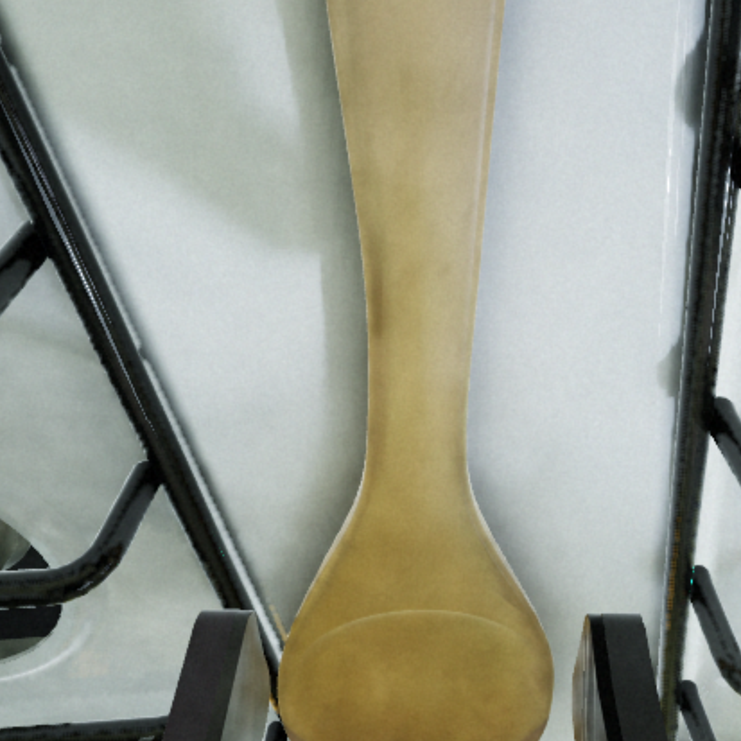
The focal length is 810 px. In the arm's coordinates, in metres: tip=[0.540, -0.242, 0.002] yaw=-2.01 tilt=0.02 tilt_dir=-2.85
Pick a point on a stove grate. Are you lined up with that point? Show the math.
Stove grate: at (706, 323)
Where the gripper would land: (424, 410)
Offset right in the picture ≈ 0.051 m
Offset up in the picture ≈ 0.009 m
Picture right, in the arm's axes = (cos(yaw), sin(yaw)) = (cos(-2.01), sin(-2.01)) = (-0.425, -0.905)
Picture up, in the arm's axes = (-sin(yaw), cos(yaw)) = (0.905, -0.425)
Move = offset right · picture right + offset up · picture up = 0.051 · (-0.425, -0.905) + 0.009 · (0.905, -0.425) = (-0.014, -0.050) m
New position = tip + move = (0.540, -0.242) + (-0.014, -0.050) = (0.526, -0.292) m
Length of the move = √((-0.014)² + (-0.050)²) = 0.052 m
Lined up (within 0.02 m)? 0.052 ≥ 0.02, so no
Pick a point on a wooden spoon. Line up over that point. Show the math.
Wooden spoon: at (383, 675)
Where the gripper would land: (424, 410)
Offset right in the picture ≈ -0.011 m
Offset up in the picture ≈ -0.103 m
Picture right, in the arm's axes = (cos(yaw), sin(yaw)) = (cos(-2.01), sin(-2.01)) = (-0.425, -0.905)
Picture up, in the arm's axes = (-sin(yaw), cos(yaw)) = (0.905, -0.425)
Move = offset right · picture right + offset up · picture up = -0.011 · (-0.425, -0.905) + (-0.103) · (0.905, -0.425) = (-0.089, 0.054) m
New position = tip + move = (0.540, -0.242) + (-0.089, 0.054) = (0.451, -0.188) m
Length of the move = √((-0.089)² + 0.054²) = 0.104 m
Lined up to begin with (within 0.02 m)? 0.104 ≥ 0.02, so no
